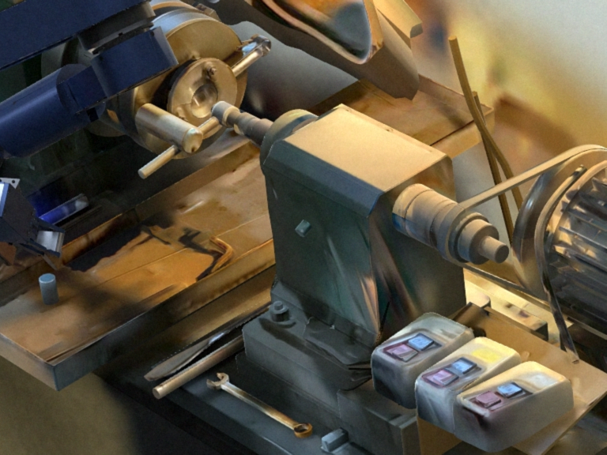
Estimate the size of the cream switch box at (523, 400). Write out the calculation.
Physical size ~ 12.3 cm
Edge pixels: (455, 435), (567, 379)
Size in the image = sqrt((567 - 455)**2 + (435 - 379)**2) = 125 px
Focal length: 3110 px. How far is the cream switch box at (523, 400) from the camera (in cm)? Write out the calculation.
Depth = focal length * physical size / size in the image = 3110 * 12.3 / 125 = 306.0 cm
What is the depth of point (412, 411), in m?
3.17
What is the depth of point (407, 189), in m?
3.17
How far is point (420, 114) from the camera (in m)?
3.73
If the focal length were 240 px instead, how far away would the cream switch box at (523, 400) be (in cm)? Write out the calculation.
Depth = focal length * physical size / size in the image = 240 * 12.3 / 125 = 23.6 cm
